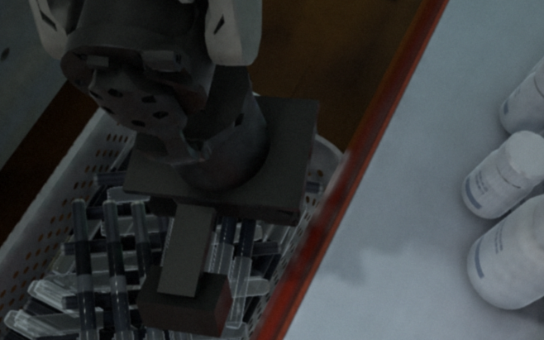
further back: the surface at (294, 50) or the black pen at pixel (116, 275): the surface at (294, 50)
further back: the surface at (201, 17) or the surface at (3, 69): the surface at (3, 69)
further back: the surface at (135, 119) or the surface at (271, 316): the surface at (271, 316)
further back: the surface at (11, 266) or the surface at (248, 107): the surface at (11, 266)
